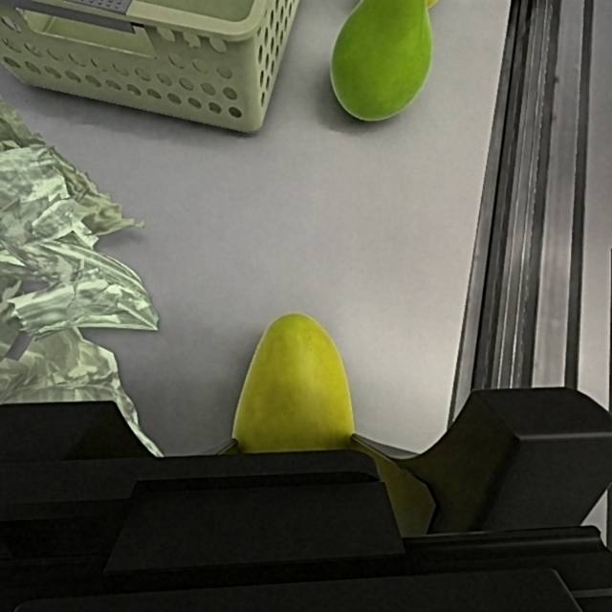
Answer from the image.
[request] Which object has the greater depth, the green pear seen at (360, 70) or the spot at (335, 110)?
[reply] Looks like the spot at (335, 110).
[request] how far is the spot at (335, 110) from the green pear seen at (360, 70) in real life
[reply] Straight line: 5.1 cm.
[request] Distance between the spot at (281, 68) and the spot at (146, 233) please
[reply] 18.1 cm
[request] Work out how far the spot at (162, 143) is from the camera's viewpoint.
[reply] Maybe 23.0 cm.
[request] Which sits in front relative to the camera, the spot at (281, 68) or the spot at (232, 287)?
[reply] The closer one is the spot at (232, 287).
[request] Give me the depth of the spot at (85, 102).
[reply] It's roughly 23.5 cm from the lens.
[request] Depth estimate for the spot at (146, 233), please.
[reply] Somewhere near 21.3 cm.
